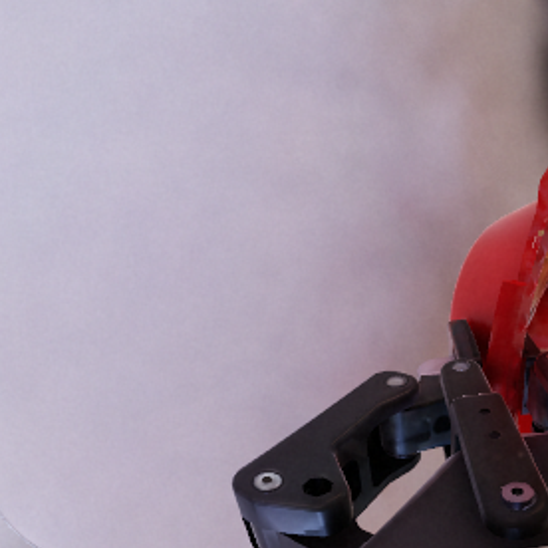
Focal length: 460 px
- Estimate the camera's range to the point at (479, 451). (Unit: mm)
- 74 millimeters.
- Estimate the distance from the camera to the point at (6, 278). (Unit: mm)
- 113 millimeters.
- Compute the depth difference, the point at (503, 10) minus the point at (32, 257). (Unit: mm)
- 115 millimeters.
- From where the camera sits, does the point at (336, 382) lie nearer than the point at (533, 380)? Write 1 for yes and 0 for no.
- 0
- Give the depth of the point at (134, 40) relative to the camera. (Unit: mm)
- 121 millimeters.
